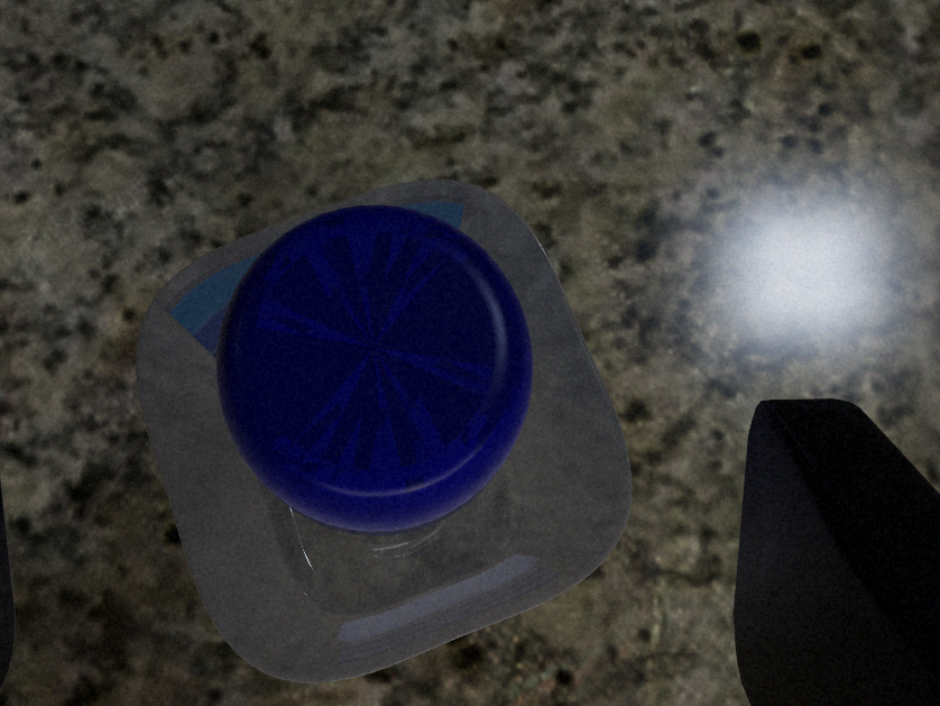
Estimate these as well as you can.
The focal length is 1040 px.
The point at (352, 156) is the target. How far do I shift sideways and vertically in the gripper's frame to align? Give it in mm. The alignment correction needed for the point at (352, 156) in the gripper's frame is 7 millimetres left and 15 millimetres down.
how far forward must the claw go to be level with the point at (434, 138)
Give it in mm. 218 millimetres along the approach axis.
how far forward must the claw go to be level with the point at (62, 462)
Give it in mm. 172 millimetres along the approach axis.
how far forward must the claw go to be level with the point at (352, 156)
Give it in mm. 215 millimetres along the approach axis.
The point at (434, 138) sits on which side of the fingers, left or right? Right, judging by the image.
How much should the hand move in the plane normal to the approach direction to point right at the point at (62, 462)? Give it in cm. The alignment correction needed for the point at (62, 462) in the gripper's frame is 8 centimetres left and 9 centimetres down.
